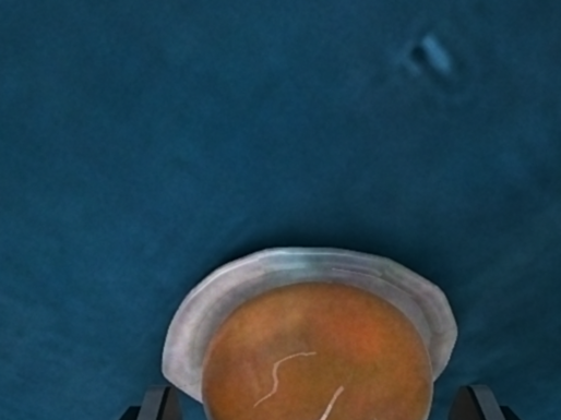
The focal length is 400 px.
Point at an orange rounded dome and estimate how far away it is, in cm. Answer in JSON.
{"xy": [333, 345], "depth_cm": 9.9}
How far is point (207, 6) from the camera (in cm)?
8.2
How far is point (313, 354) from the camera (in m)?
0.098
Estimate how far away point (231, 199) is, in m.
0.109
